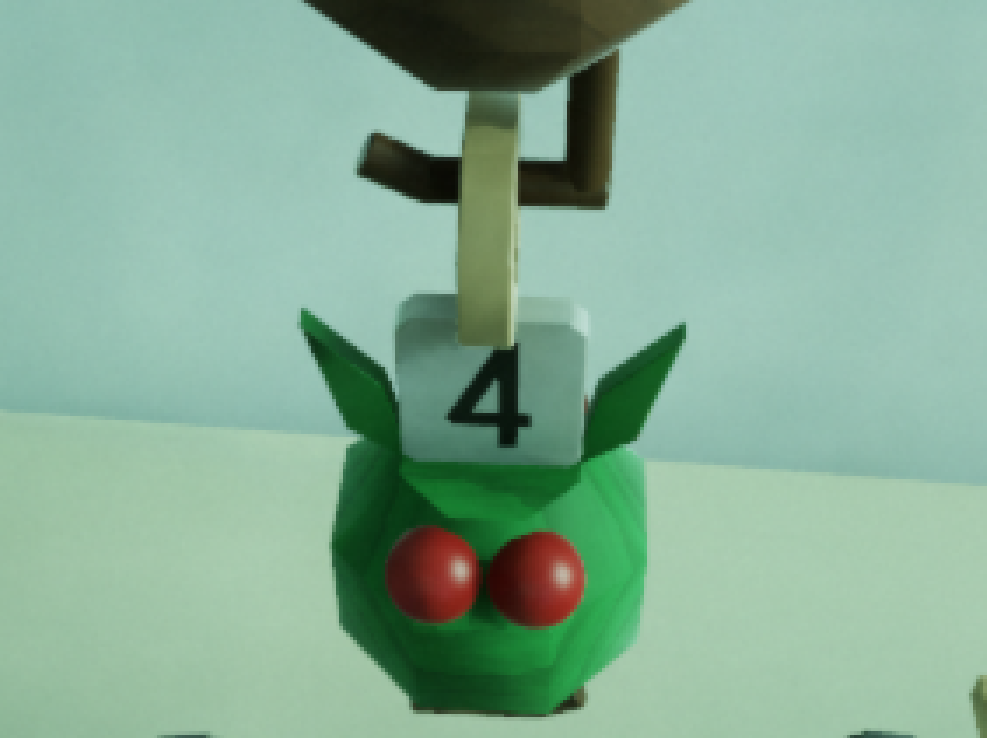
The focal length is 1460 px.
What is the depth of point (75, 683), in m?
0.38
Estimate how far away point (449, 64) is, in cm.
11.1
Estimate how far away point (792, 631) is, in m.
0.39
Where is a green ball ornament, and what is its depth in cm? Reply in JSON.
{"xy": [456, 501], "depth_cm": 15.9}
